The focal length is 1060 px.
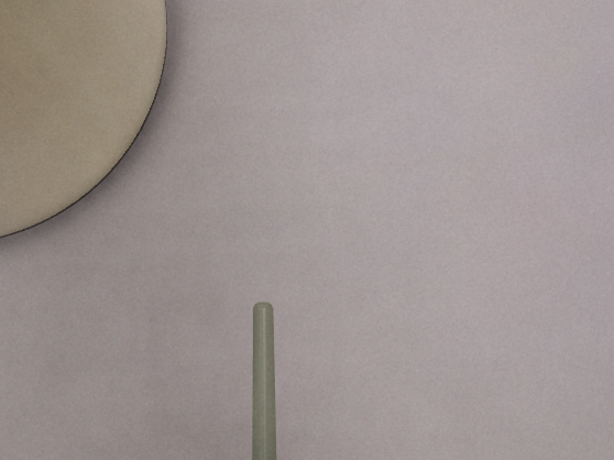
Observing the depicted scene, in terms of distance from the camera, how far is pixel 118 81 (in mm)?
330

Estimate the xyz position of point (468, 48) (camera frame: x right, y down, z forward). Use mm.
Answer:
(61, -69, 403)

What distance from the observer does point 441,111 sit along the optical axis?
15.75 inches

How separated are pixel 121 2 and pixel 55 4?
2.30 inches

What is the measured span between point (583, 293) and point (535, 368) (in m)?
0.033

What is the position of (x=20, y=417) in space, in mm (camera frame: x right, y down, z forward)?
(-104, 68, 383)

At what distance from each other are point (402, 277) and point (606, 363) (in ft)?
0.262

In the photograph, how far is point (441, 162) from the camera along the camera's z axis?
0.398m

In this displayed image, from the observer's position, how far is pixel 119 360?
38.6 cm

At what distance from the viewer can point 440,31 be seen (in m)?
0.403

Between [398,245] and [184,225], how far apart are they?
80 millimetres

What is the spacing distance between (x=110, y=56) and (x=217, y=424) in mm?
147

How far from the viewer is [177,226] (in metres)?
0.391

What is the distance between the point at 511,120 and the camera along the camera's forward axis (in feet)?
1.316

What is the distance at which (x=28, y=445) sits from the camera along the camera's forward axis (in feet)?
1.253

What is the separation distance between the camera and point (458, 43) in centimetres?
40.3

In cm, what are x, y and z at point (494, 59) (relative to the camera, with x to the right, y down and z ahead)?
(7.1, -6.5, 40.3)

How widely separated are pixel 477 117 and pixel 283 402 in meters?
0.128
